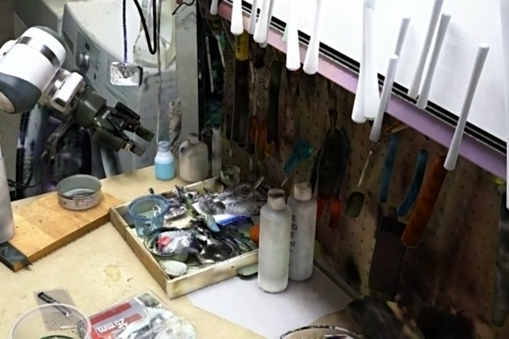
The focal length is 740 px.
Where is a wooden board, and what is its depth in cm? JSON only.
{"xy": [35, 232], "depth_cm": 135.4}
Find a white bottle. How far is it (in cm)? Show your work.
Pixel: (278, 280)
Edge pixels: (259, 239), (290, 240)
Size in pixels = √((290 - 259)² + (240 - 239)²) = 31 px
Actual size ≈ 5.0 cm
Distance = focal length · actual size / size in pixels = 740 · 5.0 / 31 = 119.4 cm
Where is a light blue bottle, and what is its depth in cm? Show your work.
Pixel: (166, 164)
Edge pixels: (164, 152), (164, 180)
Size in pixels = 180 - 152 = 28 px
Actual size ≈ 6.1 cm
Distance = focal length · actual size / size in pixels = 740 · 6.1 / 28 = 161.2 cm
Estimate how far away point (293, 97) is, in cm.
124.1
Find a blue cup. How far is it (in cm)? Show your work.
Pixel: (146, 208)
Edge pixels: (133, 221), (168, 206)
Size in pixels = √((168 - 133)² + (221 - 206)²) = 38 px
Actual size ≈ 7.0 cm
Distance = focal length · actual size / size in pixels = 740 · 7.0 / 38 = 136.3 cm
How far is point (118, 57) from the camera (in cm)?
201.0
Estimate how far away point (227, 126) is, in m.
1.483
